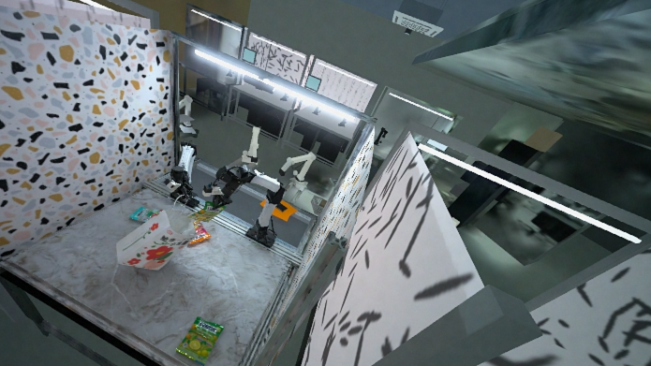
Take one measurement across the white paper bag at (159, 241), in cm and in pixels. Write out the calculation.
Real size ≈ 22.8 cm
Edges: (145, 221), (172, 258)
Apparent size = sqrt((172 - 145)^2 + (258 - 221)^2) = 46 px
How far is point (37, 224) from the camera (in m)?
1.07
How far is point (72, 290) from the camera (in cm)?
94.7
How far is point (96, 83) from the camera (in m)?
1.07
